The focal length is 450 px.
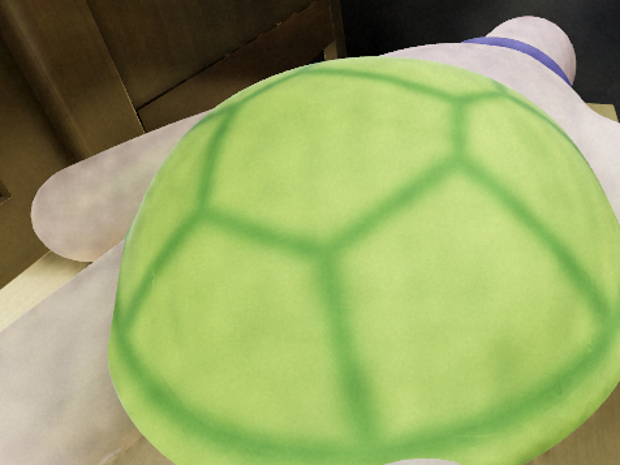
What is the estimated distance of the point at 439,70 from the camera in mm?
116

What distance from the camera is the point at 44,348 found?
12.3 centimetres

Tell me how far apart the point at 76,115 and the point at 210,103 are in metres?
0.102

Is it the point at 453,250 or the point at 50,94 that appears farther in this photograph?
the point at 50,94

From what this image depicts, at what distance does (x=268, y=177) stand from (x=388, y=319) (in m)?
0.038

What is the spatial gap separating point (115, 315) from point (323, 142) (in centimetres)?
6.4

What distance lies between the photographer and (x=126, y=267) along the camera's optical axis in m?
0.125

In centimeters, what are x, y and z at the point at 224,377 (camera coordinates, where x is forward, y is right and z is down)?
(9.3, -1.3, 2.6)

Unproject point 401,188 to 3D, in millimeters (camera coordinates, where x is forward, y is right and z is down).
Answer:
(88, 19, -9)

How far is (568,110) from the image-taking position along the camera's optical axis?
127mm

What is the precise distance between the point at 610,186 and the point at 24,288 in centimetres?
39.1

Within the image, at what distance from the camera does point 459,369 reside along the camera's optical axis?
0.262ft

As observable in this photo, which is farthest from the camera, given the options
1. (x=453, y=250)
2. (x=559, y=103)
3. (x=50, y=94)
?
(x=50, y=94)

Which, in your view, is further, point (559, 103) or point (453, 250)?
point (559, 103)

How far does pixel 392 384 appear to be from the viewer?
0.267 ft

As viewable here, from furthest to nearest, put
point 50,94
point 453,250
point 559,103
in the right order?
point 50,94
point 559,103
point 453,250

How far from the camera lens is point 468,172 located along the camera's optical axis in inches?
3.49

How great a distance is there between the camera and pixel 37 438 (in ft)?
0.387

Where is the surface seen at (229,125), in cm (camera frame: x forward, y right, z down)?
(11.6, -1.6, -2.6)

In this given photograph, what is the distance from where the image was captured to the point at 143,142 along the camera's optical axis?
17.9 centimetres

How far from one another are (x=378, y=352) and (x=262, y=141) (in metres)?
0.052

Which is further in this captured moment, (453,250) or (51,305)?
(51,305)
